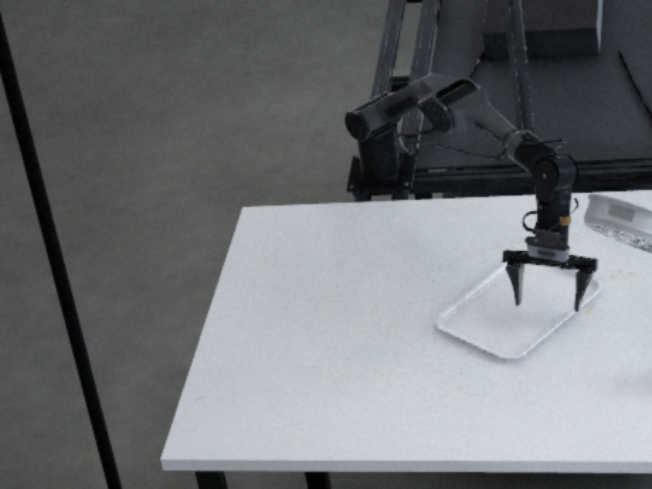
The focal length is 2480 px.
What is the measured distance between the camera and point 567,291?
4.350m

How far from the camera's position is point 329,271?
4499mm

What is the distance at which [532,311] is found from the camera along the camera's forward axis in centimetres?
431.9

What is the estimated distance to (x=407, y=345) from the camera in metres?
4.298

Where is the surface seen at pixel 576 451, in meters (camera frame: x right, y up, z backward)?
(0.406, -0.336, -4.017)

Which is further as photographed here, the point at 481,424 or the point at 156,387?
the point at 156,387

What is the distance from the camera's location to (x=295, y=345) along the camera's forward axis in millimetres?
4341

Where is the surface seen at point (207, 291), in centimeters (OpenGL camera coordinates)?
(-27.5, -10.9, -575.7)

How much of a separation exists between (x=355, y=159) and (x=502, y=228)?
37.2 centimetres

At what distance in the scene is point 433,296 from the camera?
4396mm

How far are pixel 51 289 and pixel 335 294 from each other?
5.092ft

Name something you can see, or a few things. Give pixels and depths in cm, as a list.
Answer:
- silver metal sieve [651, 227]: 397.1 cm

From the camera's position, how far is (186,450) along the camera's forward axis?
4157mm

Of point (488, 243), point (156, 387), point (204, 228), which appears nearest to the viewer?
point (488, 243)

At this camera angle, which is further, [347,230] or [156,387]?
[156,387]

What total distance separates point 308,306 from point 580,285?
508mm

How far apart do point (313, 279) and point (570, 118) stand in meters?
0.674

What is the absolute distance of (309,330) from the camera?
436.8cm
